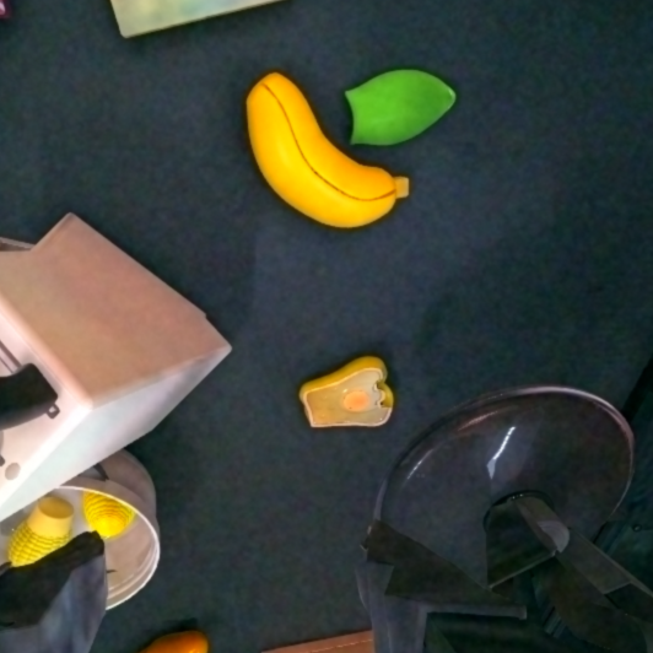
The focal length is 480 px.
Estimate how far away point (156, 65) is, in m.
0.218
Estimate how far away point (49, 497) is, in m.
0.320
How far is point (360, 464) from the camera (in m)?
0.368
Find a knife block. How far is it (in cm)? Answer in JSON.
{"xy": [86, 350], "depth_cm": 15.8}
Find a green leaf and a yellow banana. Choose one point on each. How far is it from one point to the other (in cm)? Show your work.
Green leaf: at (399, 93), depth ≈ 23.4 cm
Yellow banana: at (301, 182), depth ≈ 22.2 cm
Gap across the image ≈ 6.8 cm
Depth gap = 23.4 − 22.2 = 1.2 cm
Distance = √(gap across the image² + depth gap²) = √(6.8² + 1.2²) = 6.9 cm
